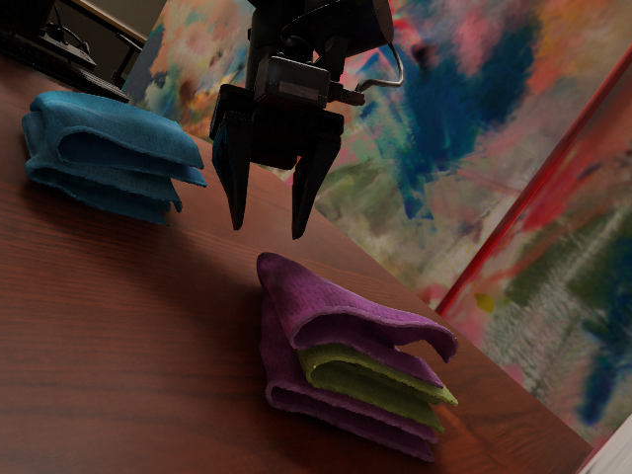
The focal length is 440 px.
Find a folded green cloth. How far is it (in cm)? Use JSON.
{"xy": [376, 379], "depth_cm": 29.9}
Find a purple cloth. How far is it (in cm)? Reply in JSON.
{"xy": [310, 317], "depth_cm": 24.3}
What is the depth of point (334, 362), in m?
0.282
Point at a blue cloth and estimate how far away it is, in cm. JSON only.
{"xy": [104, 122], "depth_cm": 33.3}
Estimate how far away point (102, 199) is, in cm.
36.0
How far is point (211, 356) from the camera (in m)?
0.262
